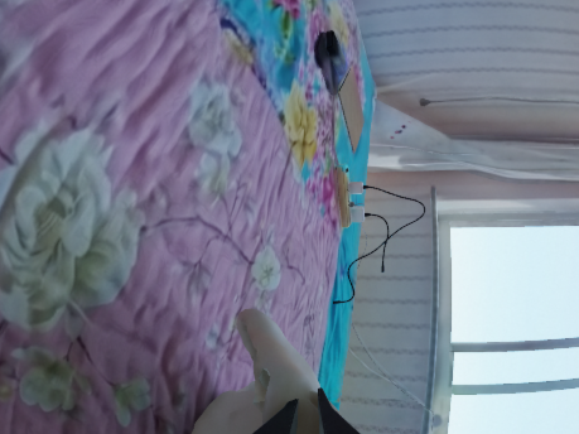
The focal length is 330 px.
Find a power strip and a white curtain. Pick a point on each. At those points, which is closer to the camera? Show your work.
Power strip: at (345, 168), depth ~ 91.5 cm
White curtain: at (555, 160), depth ~ 137.6 cm
Depths: 91.5 < 137.6
Answer: power strip
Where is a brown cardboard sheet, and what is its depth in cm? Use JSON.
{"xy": [348, 100], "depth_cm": 103.5}
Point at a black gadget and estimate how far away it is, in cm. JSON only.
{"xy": [327, 46], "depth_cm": 79.9}
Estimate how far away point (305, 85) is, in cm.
69.9
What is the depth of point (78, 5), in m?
0.176
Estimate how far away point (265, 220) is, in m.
0.505
